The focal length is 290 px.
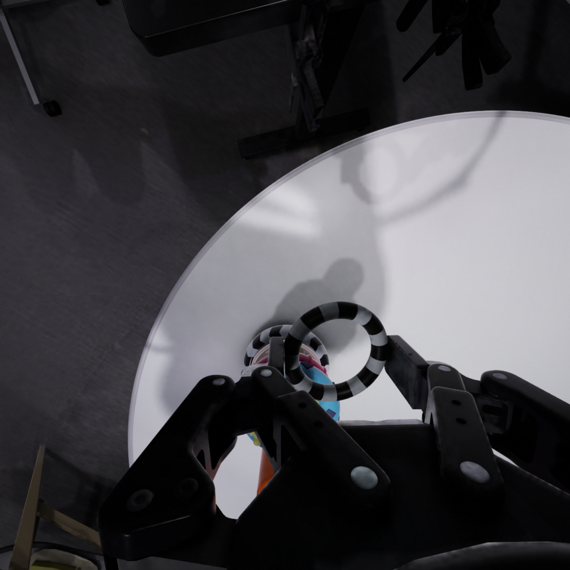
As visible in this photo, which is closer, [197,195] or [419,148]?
[419,148]

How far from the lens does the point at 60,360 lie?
4.894 feet

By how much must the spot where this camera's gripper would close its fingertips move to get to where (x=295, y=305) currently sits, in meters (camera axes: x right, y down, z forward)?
(-0.014, -0.012, 0.190)

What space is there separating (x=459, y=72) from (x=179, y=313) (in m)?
1.625

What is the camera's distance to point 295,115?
4.246 feet

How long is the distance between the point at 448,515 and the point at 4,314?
78.41 inches

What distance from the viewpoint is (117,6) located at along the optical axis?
47.00 inches

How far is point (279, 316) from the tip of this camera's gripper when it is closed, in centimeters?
19.6

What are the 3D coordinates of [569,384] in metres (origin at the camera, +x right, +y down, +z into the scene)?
(0.384, 0.135, 0.388)

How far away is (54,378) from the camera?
151.0 cm

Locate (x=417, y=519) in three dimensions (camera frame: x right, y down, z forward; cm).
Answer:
(2.8, 5.0, 6.1)

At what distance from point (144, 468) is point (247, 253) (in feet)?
0.936

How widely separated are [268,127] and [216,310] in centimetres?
120.3

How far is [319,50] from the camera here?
0.387 meters

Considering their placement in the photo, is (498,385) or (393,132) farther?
(393,132)

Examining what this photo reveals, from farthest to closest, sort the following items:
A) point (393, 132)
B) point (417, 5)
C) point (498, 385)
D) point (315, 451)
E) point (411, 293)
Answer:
point (417, 5), point (411, 293), point (393, 132), point (498, 385), point (315, 451)

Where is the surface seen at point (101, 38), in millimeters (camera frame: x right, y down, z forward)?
(-777, -1041, 1215)

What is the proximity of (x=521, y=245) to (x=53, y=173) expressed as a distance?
1.719 meters

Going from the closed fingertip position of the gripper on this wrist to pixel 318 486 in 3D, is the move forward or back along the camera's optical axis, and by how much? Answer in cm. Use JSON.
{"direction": "back", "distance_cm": 9.8}

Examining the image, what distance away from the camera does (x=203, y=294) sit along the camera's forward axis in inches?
13.87

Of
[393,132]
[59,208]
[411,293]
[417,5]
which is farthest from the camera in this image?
[59,208]

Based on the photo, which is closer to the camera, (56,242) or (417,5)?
(417,5)

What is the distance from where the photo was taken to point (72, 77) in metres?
1.240

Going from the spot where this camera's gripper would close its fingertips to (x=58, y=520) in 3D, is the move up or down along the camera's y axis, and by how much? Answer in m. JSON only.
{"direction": "down", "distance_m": 1.027}

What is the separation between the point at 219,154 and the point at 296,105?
1.338 ft

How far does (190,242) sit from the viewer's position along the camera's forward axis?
1392 millimetres

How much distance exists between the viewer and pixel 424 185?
0.333 meters
